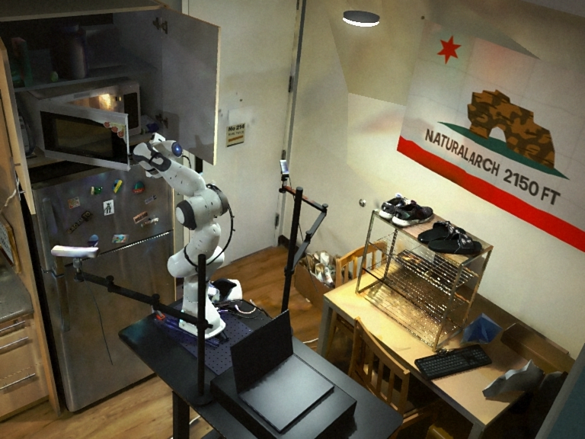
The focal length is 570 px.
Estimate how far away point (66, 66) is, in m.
2.66
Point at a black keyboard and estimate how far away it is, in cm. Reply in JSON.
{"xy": [432, 370], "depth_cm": 312.2}
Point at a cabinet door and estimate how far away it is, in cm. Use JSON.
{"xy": [183, 42], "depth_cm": 272.8}
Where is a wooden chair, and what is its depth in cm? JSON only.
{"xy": [350, 255], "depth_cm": 377.7}
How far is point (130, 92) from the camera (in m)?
2.90
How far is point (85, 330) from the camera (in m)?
3.29
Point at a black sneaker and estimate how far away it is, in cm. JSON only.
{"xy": [390, 206], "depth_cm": 316.9}
